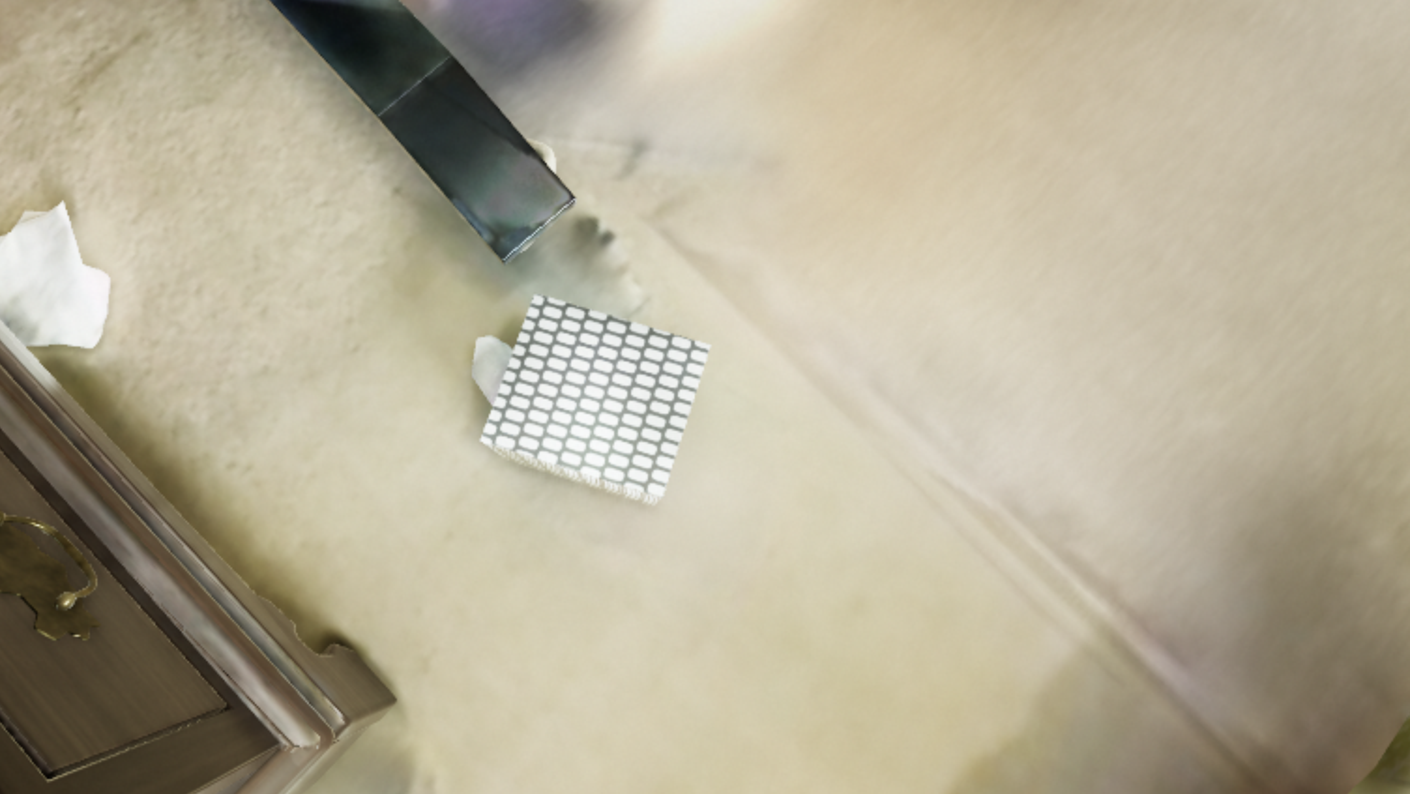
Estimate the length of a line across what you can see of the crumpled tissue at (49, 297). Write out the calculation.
True span ≈ 11.2 cm
Edge pixels: (9, 232), (79, 346)
Span in pixels = sqrt((79 - 9)^2 + (346 - 232)^2) = 134 px
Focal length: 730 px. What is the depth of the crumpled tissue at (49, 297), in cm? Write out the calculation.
Distance from the camera = focal length * true span / span in pixels = 730 * 11.2 / 134 = 61.0 cm
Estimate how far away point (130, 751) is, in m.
0.34
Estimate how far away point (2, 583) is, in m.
0.36
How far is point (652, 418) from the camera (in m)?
0.49
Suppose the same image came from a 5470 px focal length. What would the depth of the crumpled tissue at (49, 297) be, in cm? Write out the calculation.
Distance from the camera = focal length * true span / span in pixels = 5470 * 11.2 / 134 = 457.2 cm
